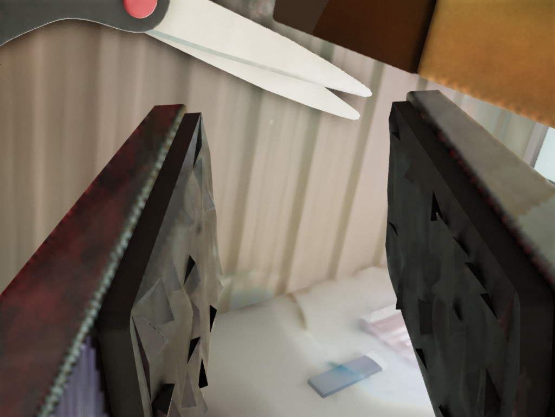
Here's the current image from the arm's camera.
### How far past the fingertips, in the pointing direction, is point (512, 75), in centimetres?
Around 13.8 cm forward.

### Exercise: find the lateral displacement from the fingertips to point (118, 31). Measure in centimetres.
From here, 4.3 cm to the left.

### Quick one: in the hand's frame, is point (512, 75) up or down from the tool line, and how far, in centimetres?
Shift 1.7 cm down.

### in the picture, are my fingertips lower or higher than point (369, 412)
In the picture, the fingertips appear higher than point (369, 412).

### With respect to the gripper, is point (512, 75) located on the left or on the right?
Right, no doubt.

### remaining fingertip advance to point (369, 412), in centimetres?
19.7 cm ahead.

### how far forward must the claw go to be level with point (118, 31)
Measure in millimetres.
93 mm.

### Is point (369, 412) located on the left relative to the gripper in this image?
No

